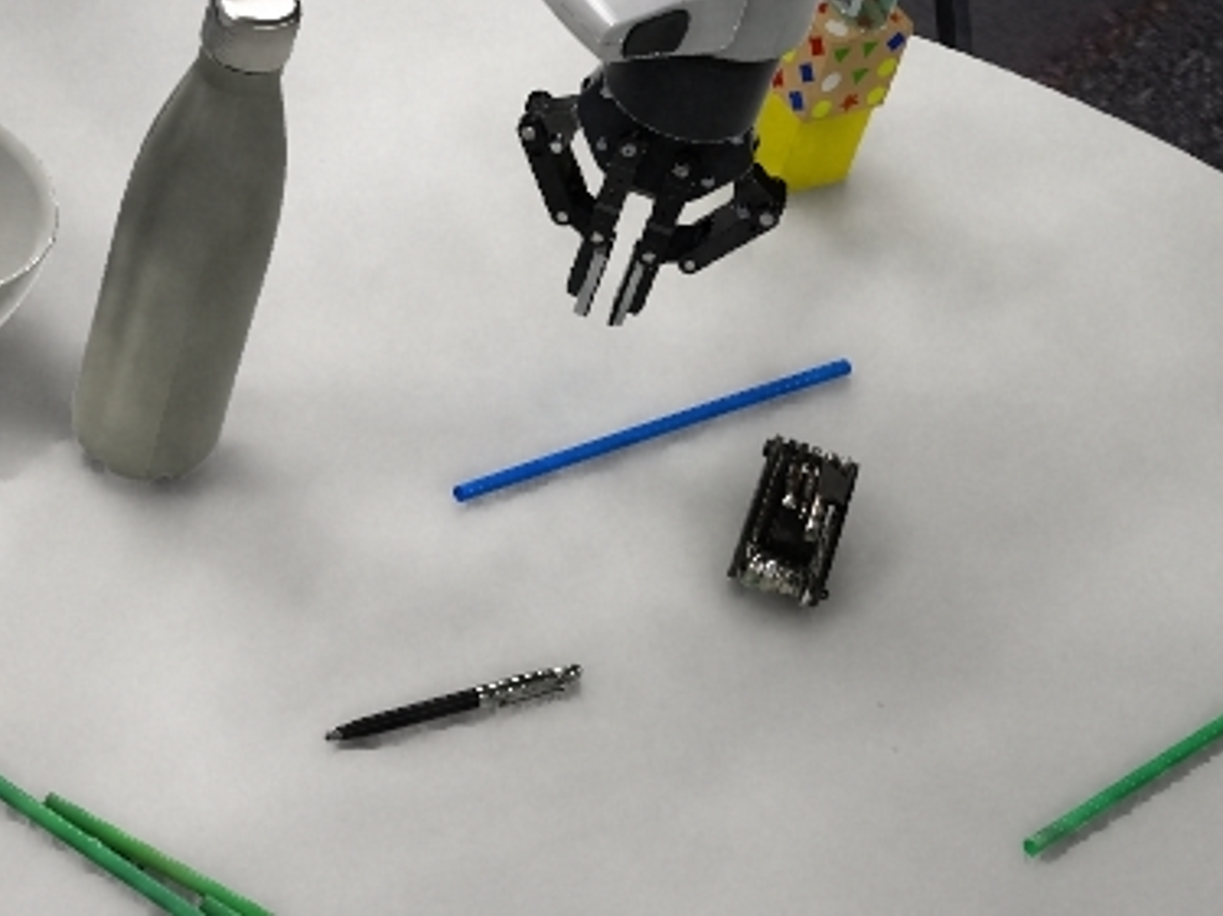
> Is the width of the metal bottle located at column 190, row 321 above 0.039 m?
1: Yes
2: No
1: Yes
